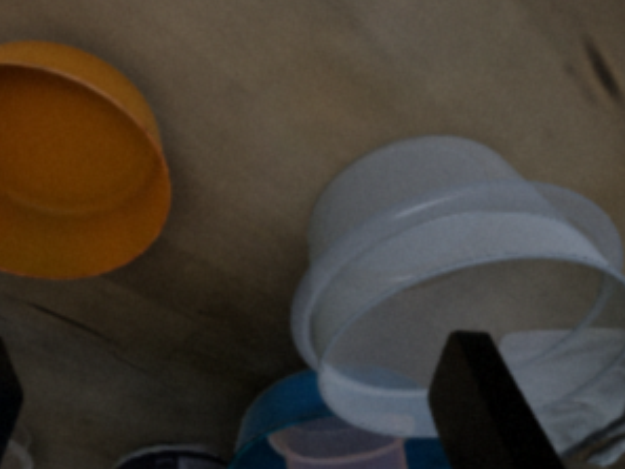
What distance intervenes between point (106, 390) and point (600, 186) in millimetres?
238

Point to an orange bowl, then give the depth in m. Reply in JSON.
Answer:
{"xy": [47, 154], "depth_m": 0.161}

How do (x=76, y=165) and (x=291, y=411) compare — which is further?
(x=291, y=411)

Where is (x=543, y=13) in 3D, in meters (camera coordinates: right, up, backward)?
(0.062, 0.062, -0.163)

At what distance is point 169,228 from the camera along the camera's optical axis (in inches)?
7.58

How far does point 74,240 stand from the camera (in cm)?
17.1

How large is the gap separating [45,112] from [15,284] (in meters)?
0.086

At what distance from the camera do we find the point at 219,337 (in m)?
0.241

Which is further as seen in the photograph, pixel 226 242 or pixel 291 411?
pixel 291 411

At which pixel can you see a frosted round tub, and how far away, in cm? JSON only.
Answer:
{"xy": [369, 339], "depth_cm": 20.4}

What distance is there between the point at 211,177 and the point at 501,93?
0.097 m

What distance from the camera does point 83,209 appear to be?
17.7 cm

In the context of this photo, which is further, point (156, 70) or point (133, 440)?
point (133, 440)

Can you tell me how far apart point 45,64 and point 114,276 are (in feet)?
0.345

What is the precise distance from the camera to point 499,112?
18.3 centimetres

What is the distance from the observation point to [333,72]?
0.163 meters

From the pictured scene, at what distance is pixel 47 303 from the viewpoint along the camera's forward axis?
209mm

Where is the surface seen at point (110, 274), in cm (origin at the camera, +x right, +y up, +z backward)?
(-8.5, -1.7, -20.4)

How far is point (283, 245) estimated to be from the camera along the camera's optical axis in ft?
0.680
